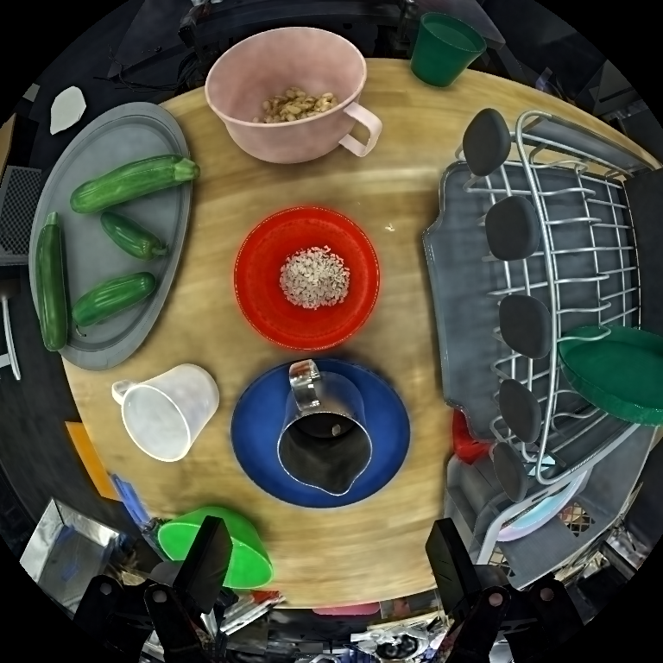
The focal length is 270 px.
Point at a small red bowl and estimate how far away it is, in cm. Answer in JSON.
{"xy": [264, 261], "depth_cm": 22.0}
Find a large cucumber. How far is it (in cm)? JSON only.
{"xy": [49, 317], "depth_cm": 19.8}
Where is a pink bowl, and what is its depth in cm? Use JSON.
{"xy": [324, 55], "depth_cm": 15.3}
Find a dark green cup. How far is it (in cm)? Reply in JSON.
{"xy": [443, 50], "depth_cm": 14.2}
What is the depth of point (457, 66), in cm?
16.0
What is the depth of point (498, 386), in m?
0.245
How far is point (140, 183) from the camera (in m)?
0.188
